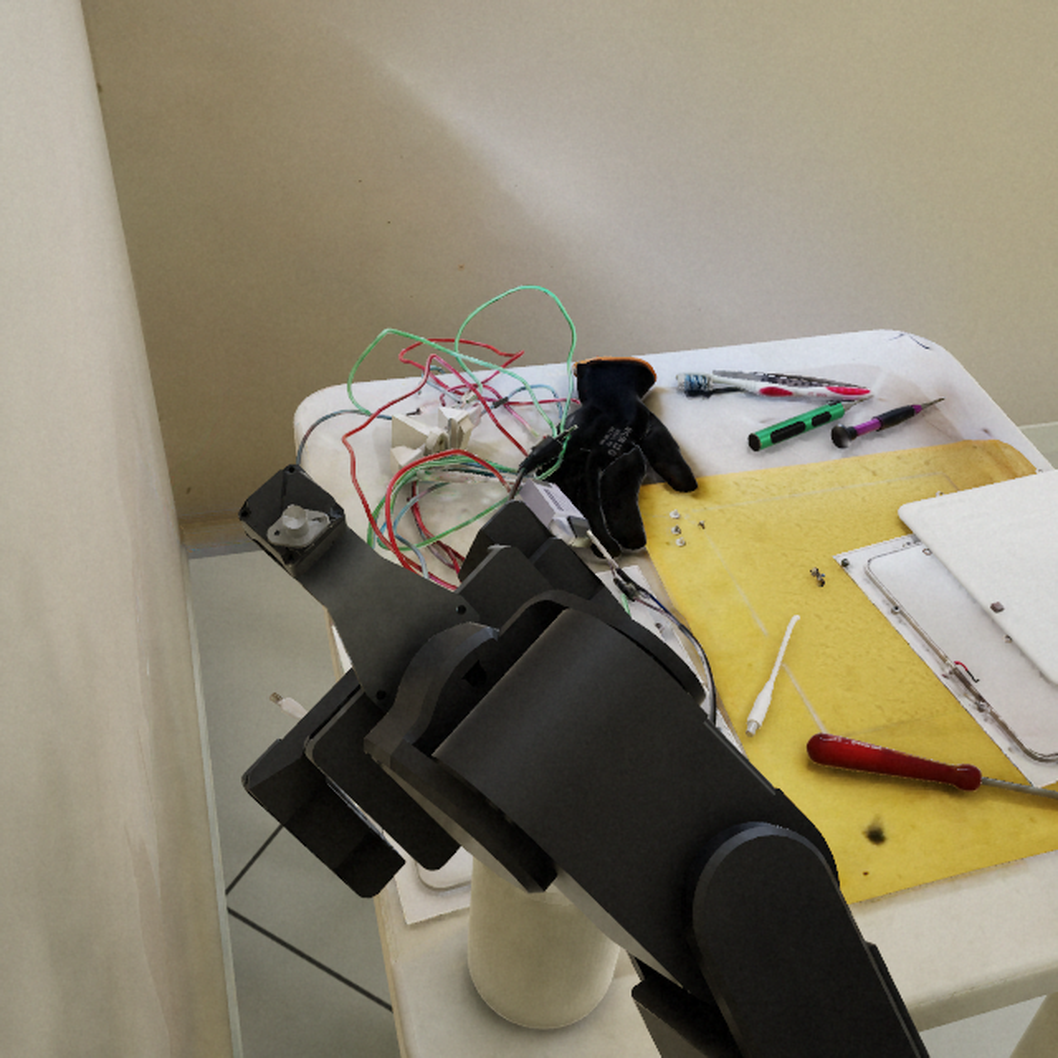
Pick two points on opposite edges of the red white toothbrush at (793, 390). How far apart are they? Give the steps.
Physical size ≈ 16.5 cm
Edges: (676, 379), (863, 398)
Size in the image = √((863 − 676)² + (398 − 379)²) = 188 px
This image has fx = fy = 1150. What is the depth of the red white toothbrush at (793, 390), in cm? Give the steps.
Depth = focal length × physical size ÷ size in the image = 1150 × 16.5 ÷ 188 = 100.9 cm
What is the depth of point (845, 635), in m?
0.794
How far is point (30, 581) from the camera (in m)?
0.425
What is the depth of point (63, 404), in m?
0.597
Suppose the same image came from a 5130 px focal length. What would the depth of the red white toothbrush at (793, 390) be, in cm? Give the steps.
Depth = focal length × physical size ÷ size in the image = 5130 × 16.5 ÷ 188 = 450.2 cm
